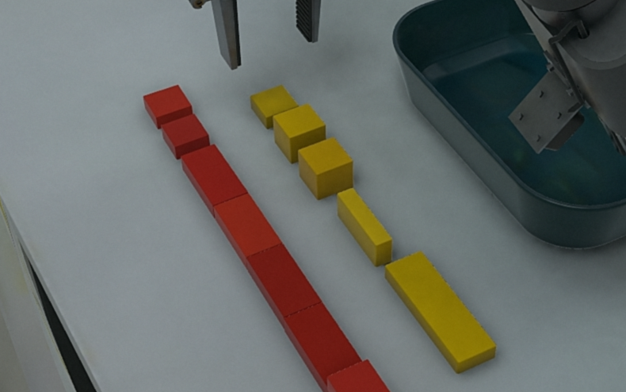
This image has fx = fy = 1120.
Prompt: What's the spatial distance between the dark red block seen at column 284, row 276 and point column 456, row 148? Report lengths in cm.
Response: about 17.2 cm

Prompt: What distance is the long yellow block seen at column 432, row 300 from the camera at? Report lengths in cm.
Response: about 71.0 cm

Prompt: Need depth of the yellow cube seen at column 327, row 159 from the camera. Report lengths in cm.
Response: about 78.6 cm

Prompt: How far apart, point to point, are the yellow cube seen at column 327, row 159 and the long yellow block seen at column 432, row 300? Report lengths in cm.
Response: about 13.5 cm

